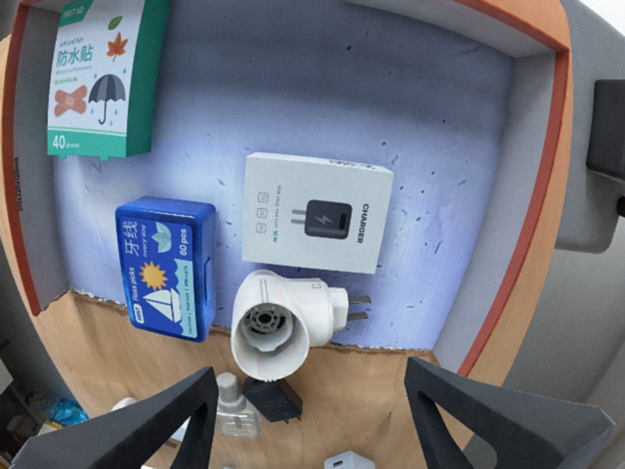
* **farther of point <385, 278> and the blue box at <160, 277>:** point <385, 278>
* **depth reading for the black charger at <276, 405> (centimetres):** 20.8
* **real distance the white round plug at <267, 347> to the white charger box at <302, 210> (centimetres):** 7.8
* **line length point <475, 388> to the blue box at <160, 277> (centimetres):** 15.8
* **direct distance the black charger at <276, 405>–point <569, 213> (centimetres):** 51.3
